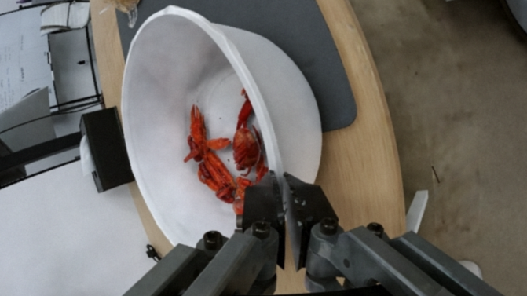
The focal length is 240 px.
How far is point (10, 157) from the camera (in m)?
0.500
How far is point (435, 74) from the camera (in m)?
0.560
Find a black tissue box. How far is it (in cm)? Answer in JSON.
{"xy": [95, 156], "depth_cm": 49.7}
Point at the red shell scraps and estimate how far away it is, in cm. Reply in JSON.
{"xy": [243, 137], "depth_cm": 21.6}
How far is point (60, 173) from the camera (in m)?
0.530
